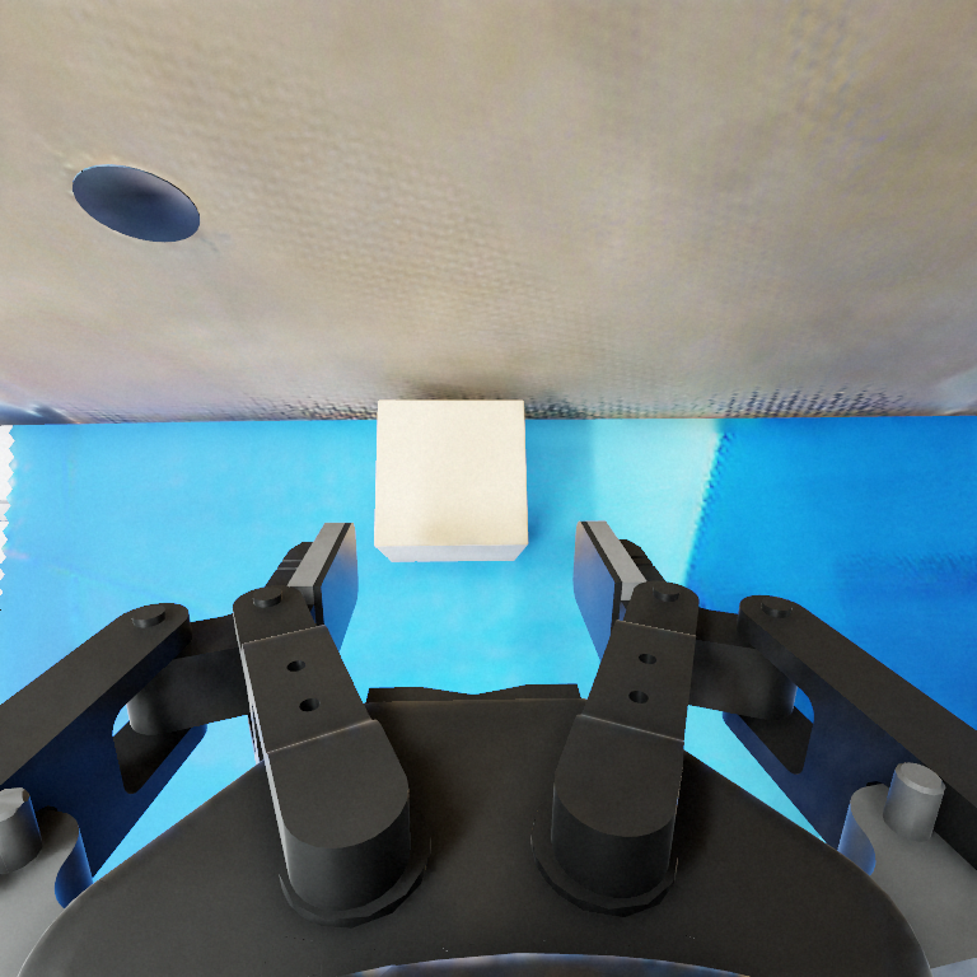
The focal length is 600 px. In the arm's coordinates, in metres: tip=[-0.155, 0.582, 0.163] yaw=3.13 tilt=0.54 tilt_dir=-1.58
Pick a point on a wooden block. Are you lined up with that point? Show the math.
Wooden block: at (472, 495)
Where the gripper would land: (464, 582)
Offset right in the picture: about 0.003 m
Offset up in the picture: about 0.024 m
Picture right, in the arm's axes = (cos(yaw), sin(yaw)) = (cos(3.13), sin(3.13)) = (-1.000, 0.012)
Picture up, in the arm's axes = (-sin(yaw), cos(yaw)) = (-0.012, -1.000)
Move = offset right * picture right + offset up * picture up = 0.003 * (-1.000, 0.012) + 0.024 * (-0.012, -1.000) = (-0.003, -0.024) m
Goal = tip + move = (-0.155, 0.582) + (-0.003, -0.024) = (-0.158, 0.558) m
Length of the move = sqrt((-0.003)^2 + (-0.024)^2) = 0.024 m
Lined up (within 0.02 m)? 0.024 >= 0.02, so no
